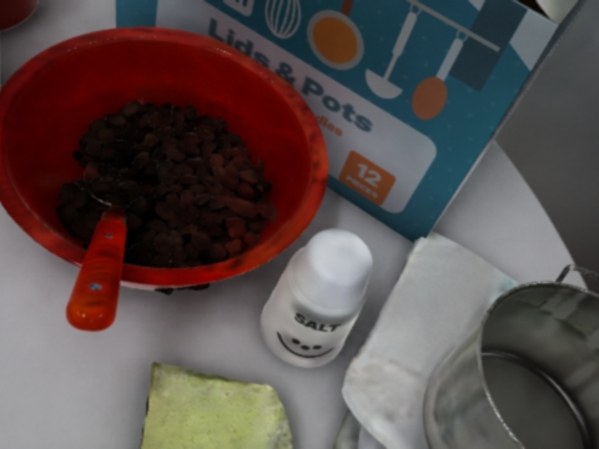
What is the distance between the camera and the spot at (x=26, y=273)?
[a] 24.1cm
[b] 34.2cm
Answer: [b]
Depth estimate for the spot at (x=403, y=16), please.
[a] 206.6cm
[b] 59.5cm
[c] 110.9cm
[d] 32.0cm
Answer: [d]
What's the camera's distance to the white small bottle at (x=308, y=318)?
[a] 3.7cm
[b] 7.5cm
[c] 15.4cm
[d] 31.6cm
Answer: [d]
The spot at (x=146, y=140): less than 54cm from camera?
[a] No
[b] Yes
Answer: [b]
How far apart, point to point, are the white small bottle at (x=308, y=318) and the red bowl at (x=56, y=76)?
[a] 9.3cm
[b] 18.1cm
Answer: [b]
